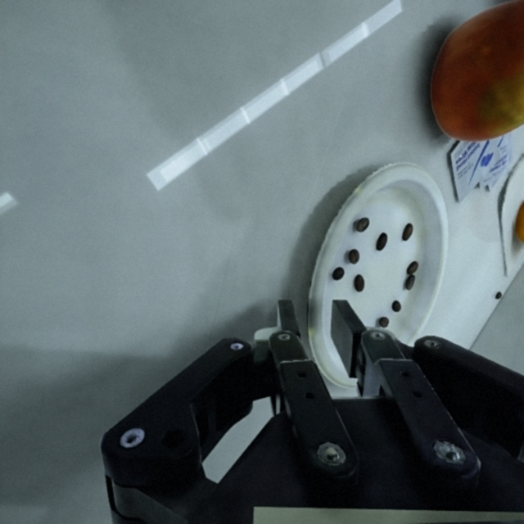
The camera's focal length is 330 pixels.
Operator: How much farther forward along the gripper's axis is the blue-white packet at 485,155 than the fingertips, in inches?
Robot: ~5.1in.
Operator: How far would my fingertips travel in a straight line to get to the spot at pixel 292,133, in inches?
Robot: ~3.7in.
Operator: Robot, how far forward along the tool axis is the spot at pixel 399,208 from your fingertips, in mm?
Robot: ~72mm.
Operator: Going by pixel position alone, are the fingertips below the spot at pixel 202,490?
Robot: No.
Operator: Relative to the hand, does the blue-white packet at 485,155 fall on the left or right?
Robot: Right.
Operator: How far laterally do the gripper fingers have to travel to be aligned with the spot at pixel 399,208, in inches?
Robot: 2.8in to the right.
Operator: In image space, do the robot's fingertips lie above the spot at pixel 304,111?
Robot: No.
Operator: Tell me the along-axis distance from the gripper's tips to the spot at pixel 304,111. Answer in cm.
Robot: ~2.0cm.
